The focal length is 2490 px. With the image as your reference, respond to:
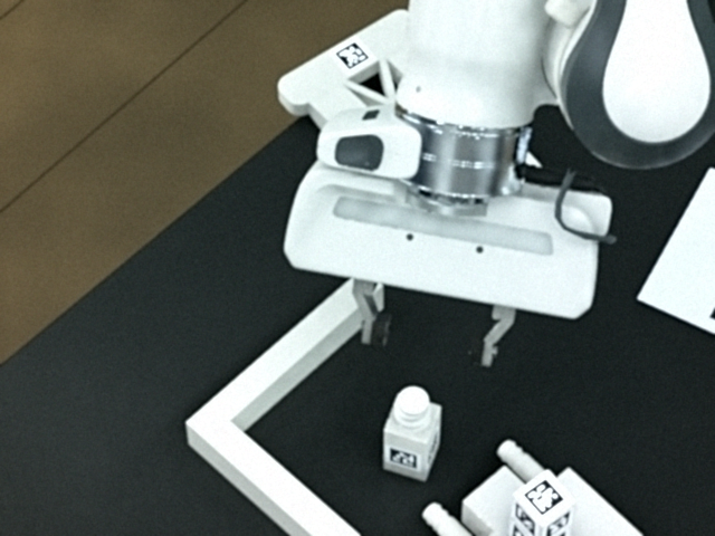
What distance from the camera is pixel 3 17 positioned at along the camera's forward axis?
2832mm

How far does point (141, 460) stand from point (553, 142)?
1.300 ft

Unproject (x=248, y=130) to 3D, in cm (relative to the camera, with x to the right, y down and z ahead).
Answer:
(-12.0, -15.3, 275.0)

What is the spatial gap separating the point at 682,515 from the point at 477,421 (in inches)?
6.09

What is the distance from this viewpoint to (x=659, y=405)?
1731 mm

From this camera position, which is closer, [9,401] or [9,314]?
[9,401]

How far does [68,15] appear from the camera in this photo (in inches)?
111.58

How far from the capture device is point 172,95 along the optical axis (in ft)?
9.10

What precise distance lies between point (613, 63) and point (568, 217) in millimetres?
146

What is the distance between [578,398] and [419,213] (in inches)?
8.78

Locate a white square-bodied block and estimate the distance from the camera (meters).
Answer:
(412, 456), 1.674 meters

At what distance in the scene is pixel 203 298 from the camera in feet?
5.83

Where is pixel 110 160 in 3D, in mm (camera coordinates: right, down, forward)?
(-272, -118, 2729)

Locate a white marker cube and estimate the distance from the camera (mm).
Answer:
(551,498), 1591 mm

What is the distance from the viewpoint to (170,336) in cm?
176.1

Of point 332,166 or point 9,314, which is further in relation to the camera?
point 9,314

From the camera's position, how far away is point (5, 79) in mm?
2786

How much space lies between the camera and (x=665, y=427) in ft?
5.65

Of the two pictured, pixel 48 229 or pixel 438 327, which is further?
pixel 48 229
